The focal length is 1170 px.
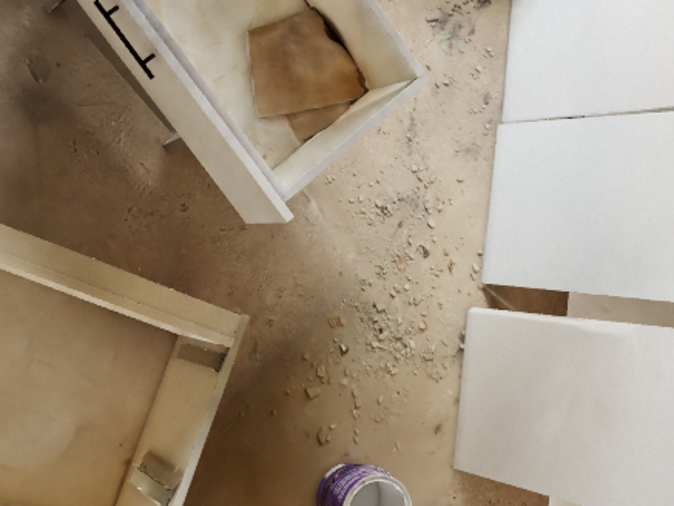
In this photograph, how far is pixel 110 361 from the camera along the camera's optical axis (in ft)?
8.784

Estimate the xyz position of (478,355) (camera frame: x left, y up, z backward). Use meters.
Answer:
(-0.361, -0.261, -2.993)

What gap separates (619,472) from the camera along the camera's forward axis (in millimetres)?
2573

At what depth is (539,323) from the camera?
2824 millimetres

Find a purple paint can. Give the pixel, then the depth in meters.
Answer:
(361, 503), 2.928 meters

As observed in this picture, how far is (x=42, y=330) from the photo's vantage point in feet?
8.588

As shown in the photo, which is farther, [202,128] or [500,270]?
[500,270]

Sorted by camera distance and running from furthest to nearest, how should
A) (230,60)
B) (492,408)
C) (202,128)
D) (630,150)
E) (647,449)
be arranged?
(492,408) → (630,150) → (647,449) → (230,60) → (202,128)

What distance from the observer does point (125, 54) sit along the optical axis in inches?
83.14

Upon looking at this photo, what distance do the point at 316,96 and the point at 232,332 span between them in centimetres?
50.8

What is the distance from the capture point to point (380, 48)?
85.42 inches

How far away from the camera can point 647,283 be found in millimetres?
2620

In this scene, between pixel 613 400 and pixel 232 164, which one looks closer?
pixel 232 164

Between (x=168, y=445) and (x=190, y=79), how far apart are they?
888mm

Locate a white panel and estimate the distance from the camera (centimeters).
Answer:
(673, 195), 258.7 centimeters

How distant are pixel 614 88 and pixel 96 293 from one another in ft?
4.315

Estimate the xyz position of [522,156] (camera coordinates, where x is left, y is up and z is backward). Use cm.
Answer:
(-47.0, 24.5, -298.9)

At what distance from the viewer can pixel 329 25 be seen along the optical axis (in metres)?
2.271

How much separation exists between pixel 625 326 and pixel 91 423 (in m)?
1.219
